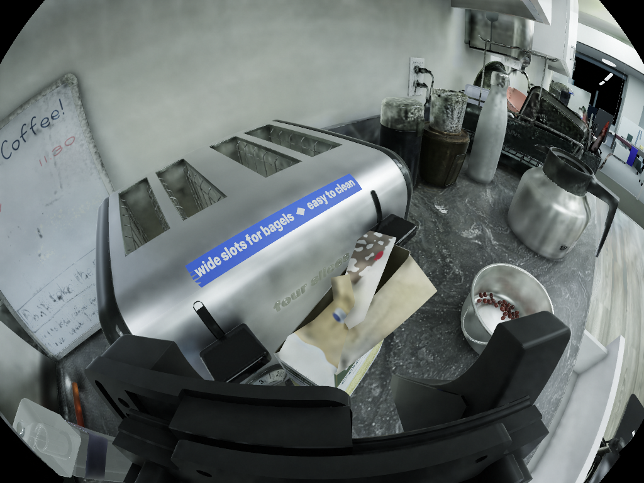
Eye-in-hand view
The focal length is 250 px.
Should the jaws be shifted right to match up with the silver coffee carafe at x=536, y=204? True or false? Answer: true
Q: lateral offset of the surface at x=448, y=214 from the end effector's fingertips. Report lengths in centimetres. Answer in a sentence. Answer: The horizontal offset in the image from the tool tip to the surface at x=448, y=214 is 22.1 cm right.
I'd like to know the vertical offset, gripper frame, from my fingers' line to the surface at x=380, y=294. Report lengths in centimetres. Answer in a sentence. Answer: According to the wrist camera, the surface at x=380, y=294 sits relative to the claw's center line at 6.3 cm up.
How deep is the silver coffee carafe relative to the fingertips, in the gripper's pointing direction? Report lengths in centimetres. Answer in a sentence. Answer: The gripper's remaining advance to be level with the silver coffee carafe is 21.1 cm.
Which way must you shift to be aligned with the surface at x=380, y=294: left or right? Tell me briefly. Answer: The surface at x=380, y=294 is positioned to the gripper's right.
